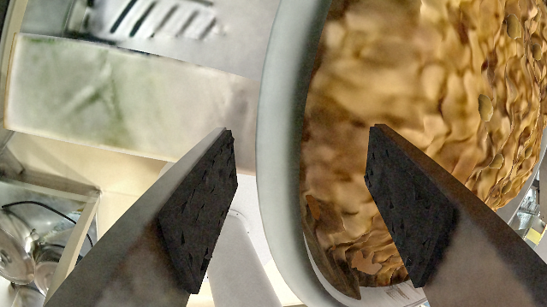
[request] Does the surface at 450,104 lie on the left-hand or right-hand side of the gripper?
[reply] right
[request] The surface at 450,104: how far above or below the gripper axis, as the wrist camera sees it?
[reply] 0.017 meters up
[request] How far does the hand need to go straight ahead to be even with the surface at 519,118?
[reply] approximately 0.058 meters
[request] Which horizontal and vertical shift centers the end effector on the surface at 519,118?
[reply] 0.167 meters right, 0.010 meters up
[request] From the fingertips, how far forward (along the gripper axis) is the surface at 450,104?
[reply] approximately 0.031 meters
